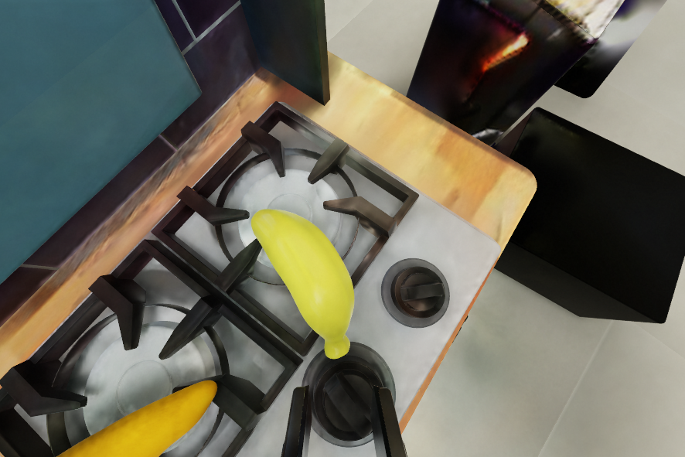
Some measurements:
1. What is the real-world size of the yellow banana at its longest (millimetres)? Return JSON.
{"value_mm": 75}
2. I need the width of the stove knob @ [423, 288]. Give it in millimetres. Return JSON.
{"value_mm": 34}
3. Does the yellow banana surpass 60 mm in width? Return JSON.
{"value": false}
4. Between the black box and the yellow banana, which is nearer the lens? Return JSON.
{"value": "yellow banana"}
